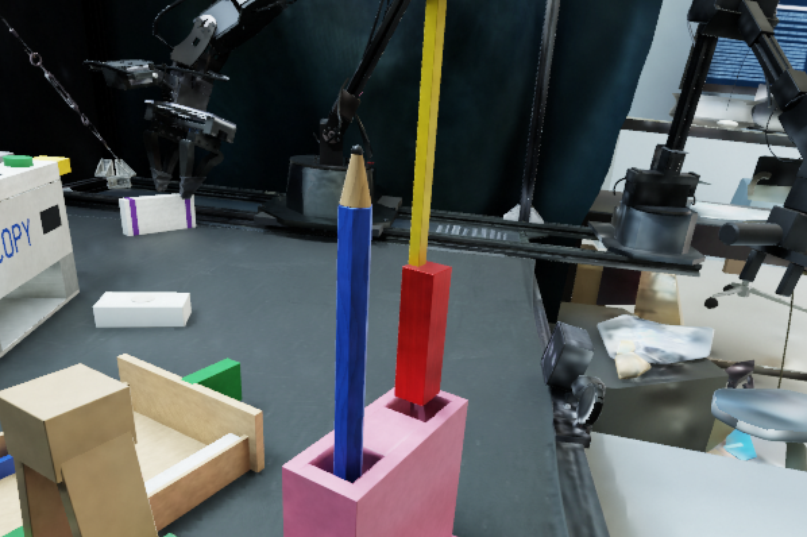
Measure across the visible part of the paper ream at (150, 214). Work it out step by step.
Actual size ≈ 9.6 cm
Endpoints: (121, 217), (194, 211)
Size in the image = √((194 - 121)² + (217 - 211)²) = 73 px
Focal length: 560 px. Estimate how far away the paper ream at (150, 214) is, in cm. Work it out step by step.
Depth = focal length · actual size / size in the image = 560 · 9.6 / 73 = 73.6 cm
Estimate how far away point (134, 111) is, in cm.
98.9
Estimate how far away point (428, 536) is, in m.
0.261
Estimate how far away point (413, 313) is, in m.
0.230
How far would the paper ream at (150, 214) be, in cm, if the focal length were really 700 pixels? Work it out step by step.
Depth = focal length · actual size / size in the image = 700 · 9.6 / 73 = 92.1 cm
